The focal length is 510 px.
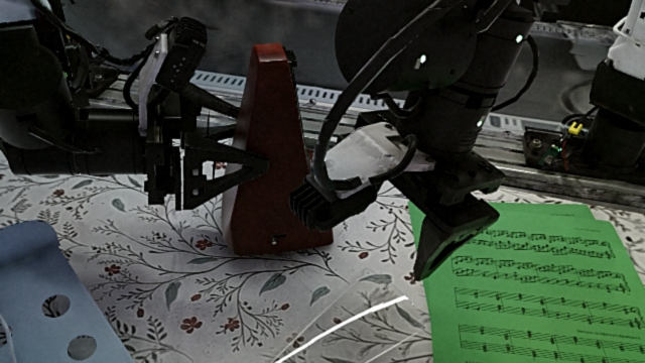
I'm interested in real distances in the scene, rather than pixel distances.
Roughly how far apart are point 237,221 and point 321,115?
282 mm

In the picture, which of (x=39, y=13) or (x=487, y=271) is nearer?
(x=39, y=13)

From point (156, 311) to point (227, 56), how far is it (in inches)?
19.75

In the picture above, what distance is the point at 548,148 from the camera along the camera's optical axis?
0.650 m

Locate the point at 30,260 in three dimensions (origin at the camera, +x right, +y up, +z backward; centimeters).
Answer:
(-24.4, -6.6, -42.4)

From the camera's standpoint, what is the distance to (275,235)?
502 mm

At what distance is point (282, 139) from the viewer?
0.445m

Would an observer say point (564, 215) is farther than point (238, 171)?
Yes

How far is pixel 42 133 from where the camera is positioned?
0.351 meters

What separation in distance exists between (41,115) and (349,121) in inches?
16.99

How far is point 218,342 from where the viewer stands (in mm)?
434

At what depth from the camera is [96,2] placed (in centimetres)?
98.4

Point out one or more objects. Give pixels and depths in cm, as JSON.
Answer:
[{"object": "green music sheet", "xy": [558, 211], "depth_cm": 58.0}]

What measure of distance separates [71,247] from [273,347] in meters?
0.236

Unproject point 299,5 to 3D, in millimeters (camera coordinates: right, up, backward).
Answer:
(-46, 355, -1023)

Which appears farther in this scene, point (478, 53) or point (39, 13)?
point (39, 13)

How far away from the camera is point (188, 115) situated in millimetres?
480

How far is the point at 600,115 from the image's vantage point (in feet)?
2.022
